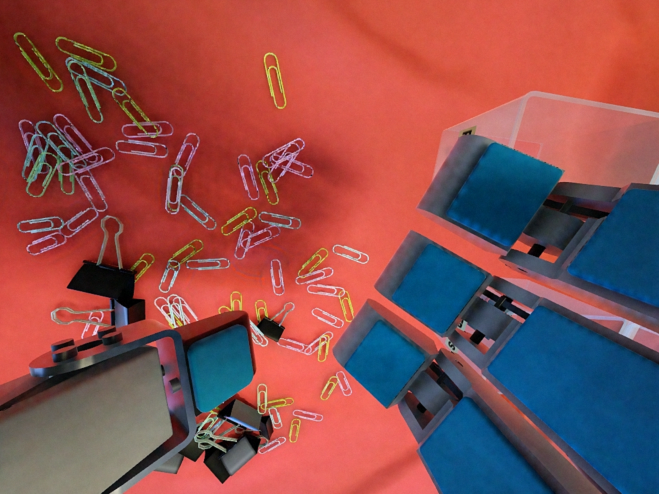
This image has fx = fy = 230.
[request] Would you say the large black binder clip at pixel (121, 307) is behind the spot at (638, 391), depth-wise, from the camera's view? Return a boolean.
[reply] True
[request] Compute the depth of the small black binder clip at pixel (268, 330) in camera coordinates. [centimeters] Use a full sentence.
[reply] The distance between the lens and the small black binder clip at pixel (268, 330) is 16.3 centimeters.
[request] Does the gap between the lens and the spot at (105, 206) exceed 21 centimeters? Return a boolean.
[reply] False
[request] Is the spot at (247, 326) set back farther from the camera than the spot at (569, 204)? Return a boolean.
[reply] True
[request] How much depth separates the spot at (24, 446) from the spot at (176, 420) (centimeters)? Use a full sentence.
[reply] The depth of the spot at (176, 420) exceeds that of the spot at (24, 446) by 3.0 centimeters.
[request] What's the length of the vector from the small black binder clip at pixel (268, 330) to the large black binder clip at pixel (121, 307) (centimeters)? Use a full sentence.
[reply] A string stretched from the small black binder clip at pixel (268, 330) to the large black binder clip at pixel (121, 307) would measure 9.3 centimeters.
